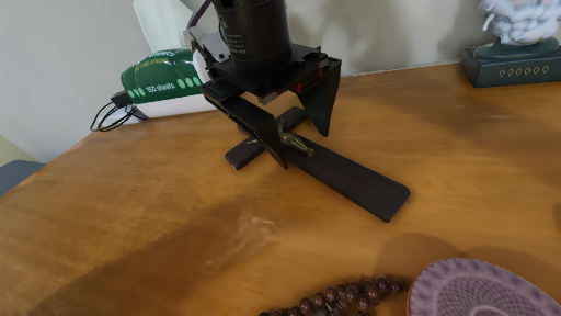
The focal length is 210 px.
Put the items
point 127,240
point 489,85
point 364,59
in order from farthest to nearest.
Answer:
1. point 364,59
2. point 489,85
3. point 127,240

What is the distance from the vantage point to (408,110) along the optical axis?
272mm

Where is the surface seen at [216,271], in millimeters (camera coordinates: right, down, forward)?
(-57, 100, 184)

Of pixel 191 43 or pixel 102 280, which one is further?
pixel 191 43

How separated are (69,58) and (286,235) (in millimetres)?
851

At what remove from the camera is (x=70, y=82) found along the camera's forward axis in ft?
2.320

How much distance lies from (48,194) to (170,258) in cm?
33.8

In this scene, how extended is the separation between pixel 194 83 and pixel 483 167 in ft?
1.385

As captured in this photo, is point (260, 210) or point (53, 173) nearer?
point (260, 210)

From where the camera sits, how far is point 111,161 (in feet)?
1.286

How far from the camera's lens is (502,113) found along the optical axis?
22.6 centimetres

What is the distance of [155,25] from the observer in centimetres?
41.0

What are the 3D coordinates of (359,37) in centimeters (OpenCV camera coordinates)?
(13.5, -20.3, 35.3)

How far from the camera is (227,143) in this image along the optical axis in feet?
1.085

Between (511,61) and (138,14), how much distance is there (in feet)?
1.923

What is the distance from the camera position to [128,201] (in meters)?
0.290

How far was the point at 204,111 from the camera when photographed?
44.6 centimetres
